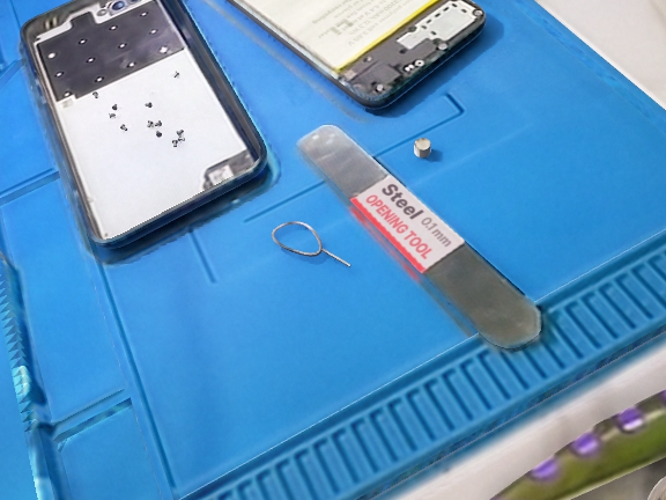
Depth estimate for the disassembled phone component at (168, 183), please.
About 0.237 m.

Please compute the straight-line distance between the silver metal pry card at (505, 314) and the disassembled phone component at (168, 183).
About 0.139 m.

What distance is the silver metal pry card at (505, 314) from the camera at?
About 0.191 m.

What's the distance to the point at (556, 323) from the camera position?
About 0.188 m.

Give an estimate of the distance between the point at (556, 323) and the point at (323, 186).
About 0.098 m.

What depth would a depth sensor at the camera report for the point at (130, 230)?
About 0.220 m.

Compute the depth of the point at (286, 149) in camera coordinates.
About 0.242 m.

what is distance of the point at (323, 186) to the camera
About 0.230 m.

